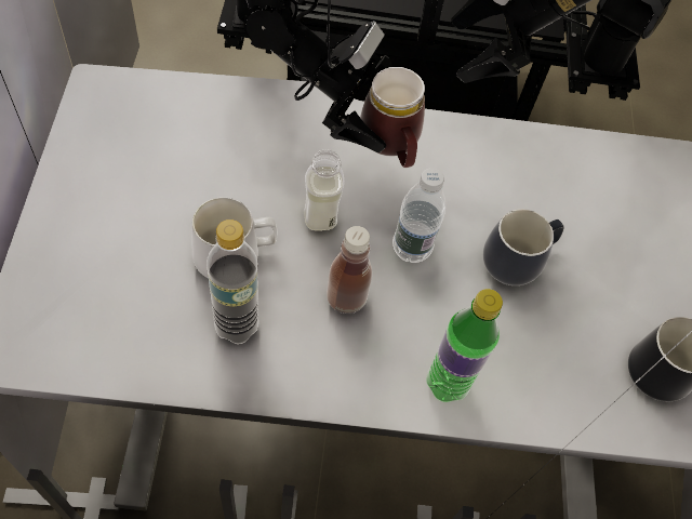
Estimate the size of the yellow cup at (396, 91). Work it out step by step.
True size ≈ 7.3 cm
Edge pixels: (371, 91), (424, 91)
Size in pixels = 424 − 371 = 53 px
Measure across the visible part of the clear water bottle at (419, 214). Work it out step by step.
True size ≈ 5.9 cm
Edge pixels: (401, 208), (442, 222)
Size in pixels = √((442 − 401)² + (222 − 208)²) = 43 px
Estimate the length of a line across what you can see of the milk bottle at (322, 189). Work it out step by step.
True size ≈ 5.1 cm
Edge pixels: (306, 189), (342, 190)
Size in pixels = √((342 − 306)² + (190 − 189)²) = 36 px
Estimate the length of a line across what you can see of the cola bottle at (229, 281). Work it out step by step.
True size ≈ 5.8 cm
Edge pixels: (208, 282), (257, 280)
Size in pixels = √((257 − 208)² + (282 − 280)²) = 49 px
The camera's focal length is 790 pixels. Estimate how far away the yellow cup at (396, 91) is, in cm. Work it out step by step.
Depth = focal length × true size ÷ size in pixels = 790 × 7.3 ÷ 53 = 108.8 cm
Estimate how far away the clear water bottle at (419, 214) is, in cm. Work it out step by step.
Depth = focal length × true size ÷ size in pixels = 790 × 5.9 ÷ 43 = 108.4 cm
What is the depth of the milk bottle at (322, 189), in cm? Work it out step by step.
Depth = focal length × true size ÷ size in pixels = 790 × 5.1 ÷ 36 = 111.9 cm
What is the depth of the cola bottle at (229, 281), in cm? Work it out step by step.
Depth = focal length × true size ÷ size in pixels = 790 × 5.8 ÷ 49 = 93.5 cm
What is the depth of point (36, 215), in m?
1.150
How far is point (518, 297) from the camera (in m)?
1.148
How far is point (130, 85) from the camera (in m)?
1.295
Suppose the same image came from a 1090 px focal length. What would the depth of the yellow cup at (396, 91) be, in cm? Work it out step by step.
Depth = focal length × true size ÷ size in pixels = 1090 × 7.3 ÷ 53 = 150.1 cm
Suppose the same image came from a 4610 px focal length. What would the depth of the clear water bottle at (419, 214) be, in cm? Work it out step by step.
Depth = focal length × true size ÷ size in pixels = 4610 × 5.9 ÷ 43 = 632.5 cm
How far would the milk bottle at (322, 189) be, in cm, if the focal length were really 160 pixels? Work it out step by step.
Depth = focal length × true size ÷ size in pixels = 160 × 5.1 ÷ 36 = 22.7 cm
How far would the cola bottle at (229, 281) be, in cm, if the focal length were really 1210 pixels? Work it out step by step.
Depth = focal length × true size ÷ size in pixels = 1210 × 5.8 ÷ 49 = 143.2 cm
